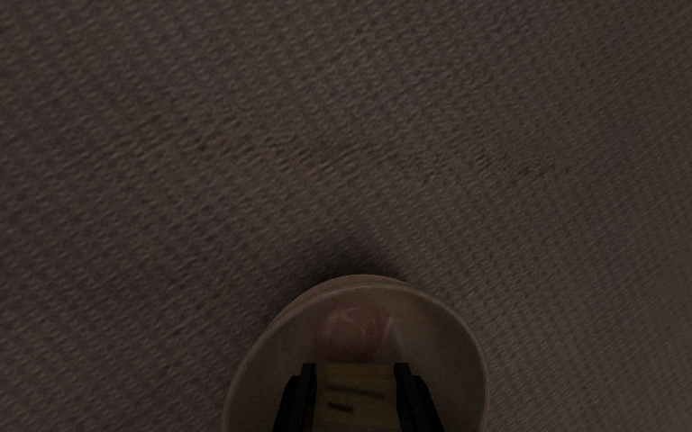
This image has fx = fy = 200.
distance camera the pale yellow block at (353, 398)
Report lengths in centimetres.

10.5 cm

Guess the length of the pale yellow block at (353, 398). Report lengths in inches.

1.7 in

